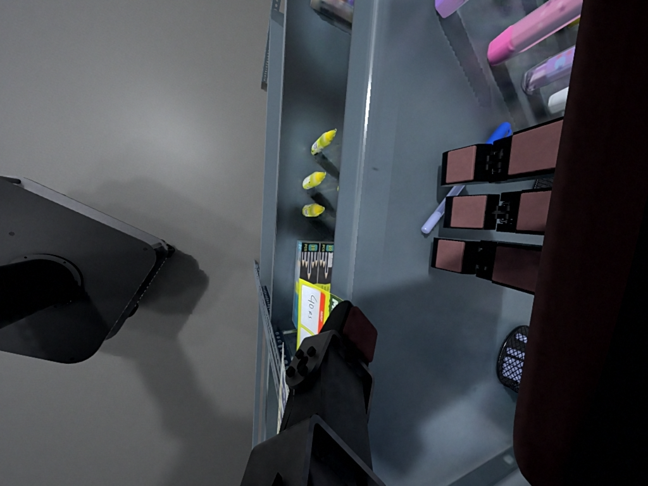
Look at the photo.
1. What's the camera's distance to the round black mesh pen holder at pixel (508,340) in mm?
245
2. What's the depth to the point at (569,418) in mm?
12
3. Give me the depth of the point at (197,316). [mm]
1271
